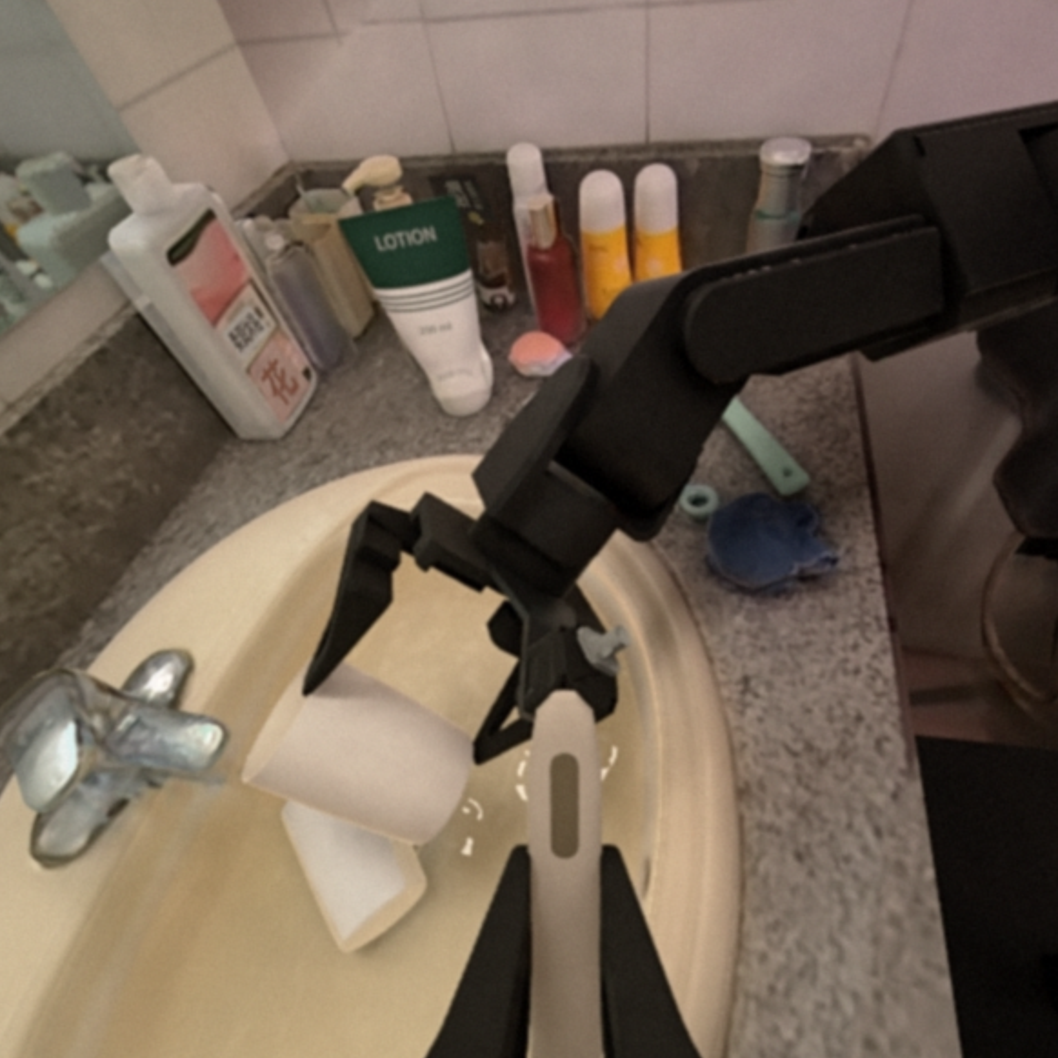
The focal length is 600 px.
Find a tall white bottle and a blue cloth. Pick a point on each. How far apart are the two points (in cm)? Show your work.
Tall white bottle: at (262, 391), depth: about 55.4 cm
Blue cloth: at (753, 548), depth: about 40.5 cm
Difference in the image plane: about 42.9 cm
Depth difference = 55.4 - 40.5 = 14.9 cm
Distance = sqrt(difference in the image plane^2 + depth difference^2) = sqrt(42.9^2 + 14.9^2) = 45.4 cm
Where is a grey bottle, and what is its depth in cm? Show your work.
Pixel: (317, 317)
Opposite edges: (284, 256), (340, 368)
Apparent size = sqrt((340 - 284)^2 + (368 - 256)^2) = 125 px
Real size: about 12.7 cm
Distance from the camera = focal length * real size / apparent size = 600 * 12.7 / 125 = 61.0 cm
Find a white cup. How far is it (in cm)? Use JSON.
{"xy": [373, 746], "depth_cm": 27.8}
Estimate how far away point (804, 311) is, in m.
0.265
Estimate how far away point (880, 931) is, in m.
0.294
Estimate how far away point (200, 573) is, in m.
0.475
